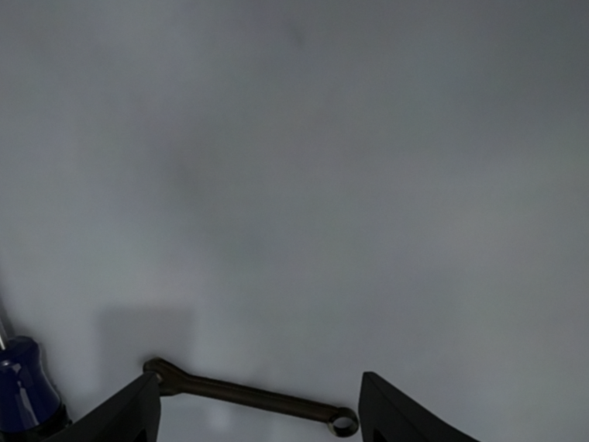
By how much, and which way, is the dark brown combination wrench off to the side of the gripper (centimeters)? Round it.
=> Left: 5 cm.
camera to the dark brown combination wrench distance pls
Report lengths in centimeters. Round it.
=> 23 cm.
